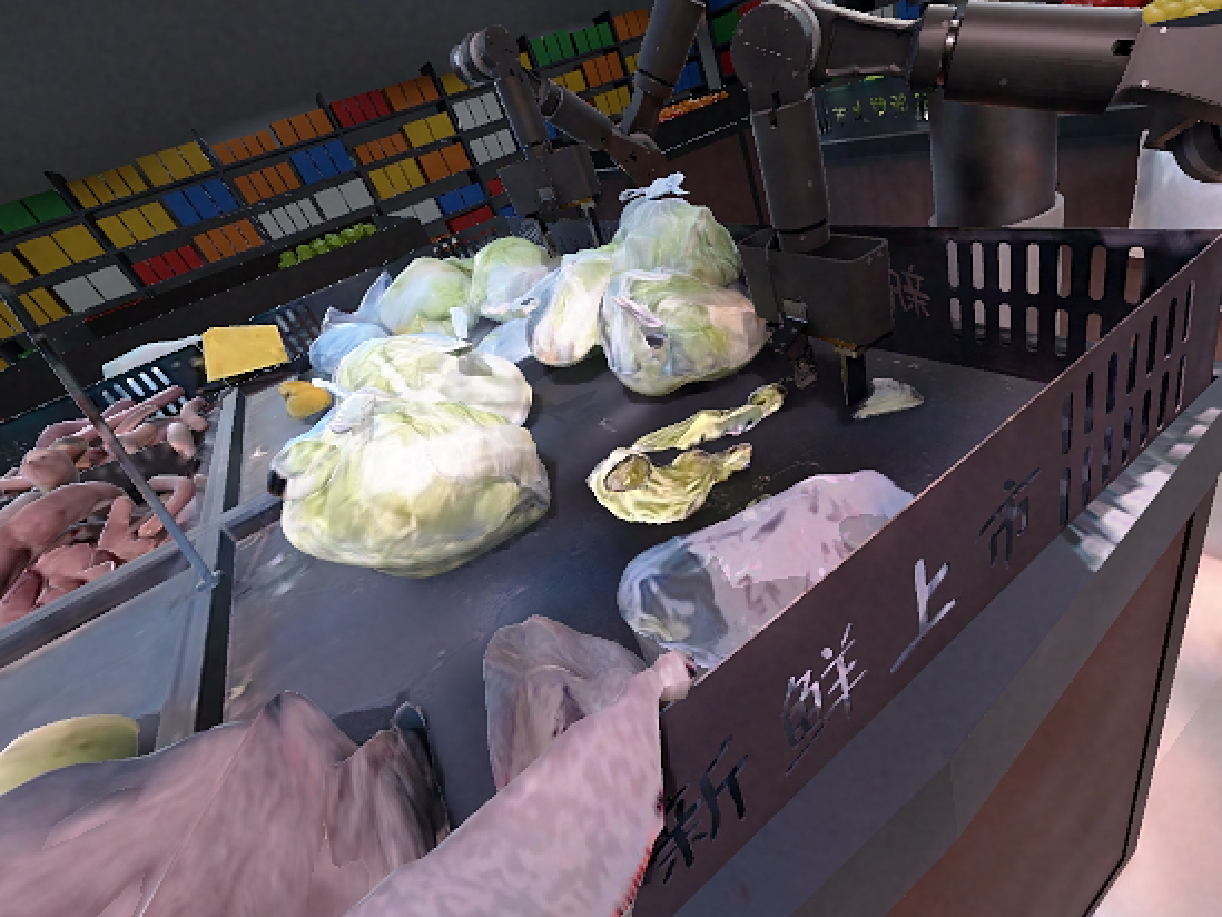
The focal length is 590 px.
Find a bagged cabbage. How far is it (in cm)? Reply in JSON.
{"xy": [406, 455], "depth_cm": 51.3}
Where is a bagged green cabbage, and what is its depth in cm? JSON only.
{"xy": [684, 243], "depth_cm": 74.5}
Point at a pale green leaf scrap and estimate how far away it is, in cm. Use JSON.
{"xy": [878, 401], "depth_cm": 61.2}
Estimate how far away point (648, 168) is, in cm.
111.1
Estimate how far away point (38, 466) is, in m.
0.757
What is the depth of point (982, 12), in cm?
38.5
